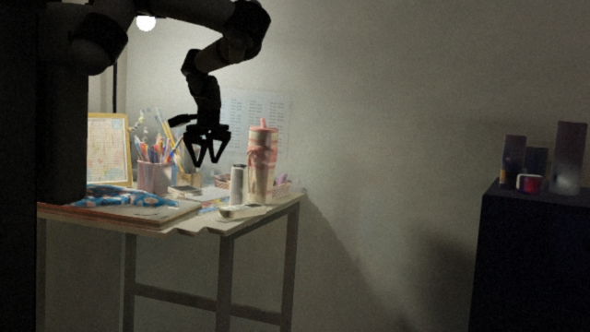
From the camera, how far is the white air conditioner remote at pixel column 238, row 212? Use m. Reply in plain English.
It's roughly 1.89 m from the lens.
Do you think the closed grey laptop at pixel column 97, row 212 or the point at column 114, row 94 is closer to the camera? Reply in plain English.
The closed grey laptop at pixel column 97, row 212, it seems.
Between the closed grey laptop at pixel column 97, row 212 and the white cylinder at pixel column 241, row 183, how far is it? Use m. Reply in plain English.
I get 0.40 m.
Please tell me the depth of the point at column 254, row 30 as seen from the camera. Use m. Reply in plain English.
Roughly 1.40 m.
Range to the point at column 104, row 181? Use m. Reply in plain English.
2.17 m from the camera.
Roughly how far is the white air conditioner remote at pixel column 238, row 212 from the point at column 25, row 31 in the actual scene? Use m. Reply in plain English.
That's roughly 0.75 m.
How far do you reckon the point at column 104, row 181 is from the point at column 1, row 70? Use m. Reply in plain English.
0.89 m or so.
